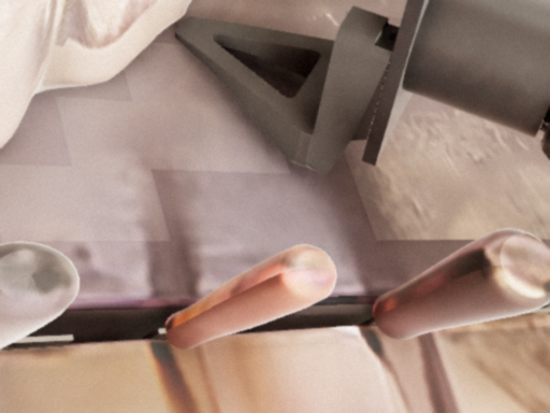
- the surface at (316, 95)/the reddish-pink handled knife @ (277, 285) closer to camera: the reddish-pink handled knife @ (277, 285)
- farther item, the surface at (54, 316) vs the brown handled knife @ (503, 281): the brown handled knife @ (503, 281)
- depth order the surface at (540, 284) vs the surface at (390, 145) - farther: the surface at (390, 145)
- distance from camera to the surface at (30, 72): 39.9 centimetres
- depth to the surface at (284, 89): 49.7 centimetres
- camera depth of the surface at (302, 208): 46.3 centimetres
- Euclidean distance the brown handled knife @ (503, 281) to the reddish-pink handled knife @ (277, 285): 7.0 centimetres
